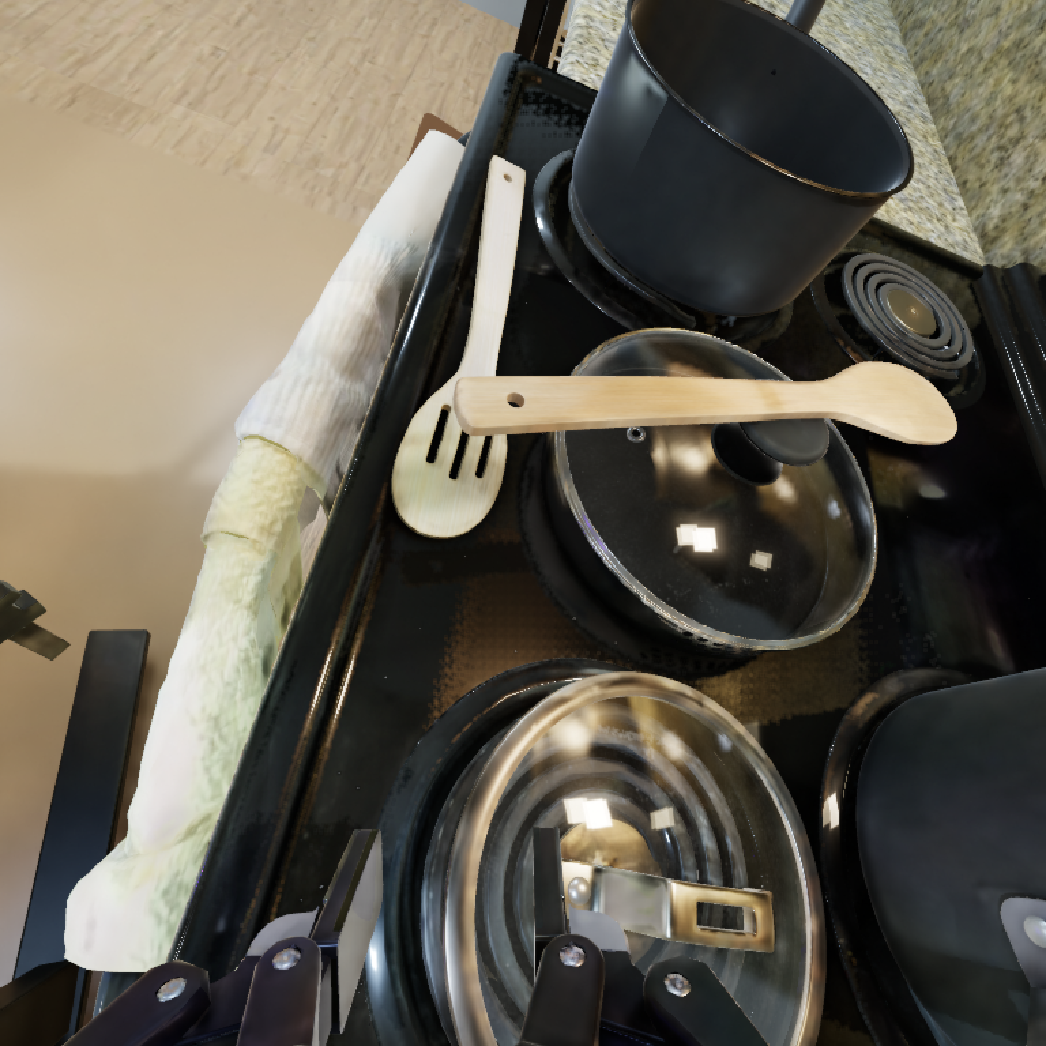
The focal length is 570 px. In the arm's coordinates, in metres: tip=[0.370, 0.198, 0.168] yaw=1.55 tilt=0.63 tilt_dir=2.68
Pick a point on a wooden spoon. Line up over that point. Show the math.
Wooden spoon: pixel (913, 403)
Going straight down, the gripper lands at: (413, 841)
Offset right in the image ≈ 0.242 m
Offset up in the image ≈ 0.209 m
Image right, in the arm's axes = (cos(yaw), sin(yaw)) = (cos(1.55), sin(1.55)) = (0.021, 1.000)
Image up, in the arm's axes = (-sin(yaw), cos(yaw)) = (-1.000, 0.021)
Move = offset right × image right + offset up × image up = 0.242 × (0.021, 1.000) + 0.209 × (-1.000, 0.021) = (-0.204, 0.246) m
New position = tip + move = (0.370, 0.198) + (-0.204, 0.246) = (0.166, 0.444) m
Distance to move = √((-0.204)² + 0.246²) = 0.320 m
Already lined up (within 0.02 m)? 0.320 ≥ 0.02, so no
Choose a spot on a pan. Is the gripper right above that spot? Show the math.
Pan: pixel (772, 531)
Going straight down, the gripper lands at: (413, 841)
Offset right in the image ≈ 0.163 m
Offset up in the image ≈ 0.137 m
Image right, in the arm's axes = (cos(yaw), sin(yaw)) = (cos(1.55), sin(1.55)) = (0.021, 1.000)
Image up, in the arm's axes = (-sin(yaw), cos(yaw)) = (-1.000, 0.021)
Move = offset right × image right + offset up × image up = 0.163 × (0.021, 1.000) + 0.137 × (-1.000, 0.021) = (-0.134, 0.166) m
New position = tip + move = (0.370, 0.198) + (-0.134, 0.166) = (0.236, 0.364) m
Distance to move = √((-0.134)² + 0.166²) = 0.213 m
Lined up (within 0.02 m)? 0.213 ≥ 0.02, so no
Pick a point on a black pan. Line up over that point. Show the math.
Black pan: pixel (736, 149)
Going straight down, the gripper lands at: (413, 841)
Offset right in the image ≈ 0.130 m
Offset up in the image ≈ 0.332 m
Image right, in the arm's axes = (cos(yaw), sin(yaw)) = (cos(1.55), sin(1.55)) = (0.021, 1.000)
Image up, in the arm's axes = (-sin(yaw), cos(yaw)) = (-1.000, 0.021)
Move = offset right × image right + offset up × image up = 0.130 × (0.021, 1.000) + 0.332 × (-1.000, 0.021) = (-0.329, 0.137) m
New position = tip + move = (0.370, 0.198) + (-0.329, 0.137) = (0.041, 0.335) m
Distance to move = √((-0.329)² + 0.137²) = 0.356 m
Already lined up (within 0.02 m)? 0.356 ≥ 0.02, so no
